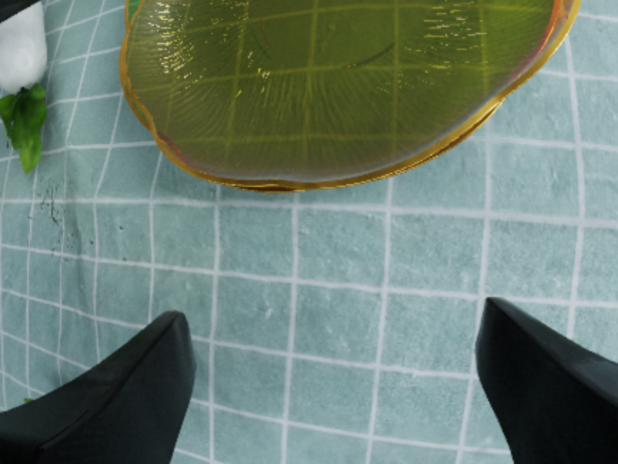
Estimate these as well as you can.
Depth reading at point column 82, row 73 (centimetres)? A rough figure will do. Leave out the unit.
28
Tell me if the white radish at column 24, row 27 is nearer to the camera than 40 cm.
Yes
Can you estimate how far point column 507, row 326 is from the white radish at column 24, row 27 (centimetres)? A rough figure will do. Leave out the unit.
39
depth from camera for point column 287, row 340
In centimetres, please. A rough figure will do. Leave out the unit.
22
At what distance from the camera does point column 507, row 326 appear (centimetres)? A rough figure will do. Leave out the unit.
10
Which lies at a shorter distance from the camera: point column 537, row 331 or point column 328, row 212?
point column 537, row 331
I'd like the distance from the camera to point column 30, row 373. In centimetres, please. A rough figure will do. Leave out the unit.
29
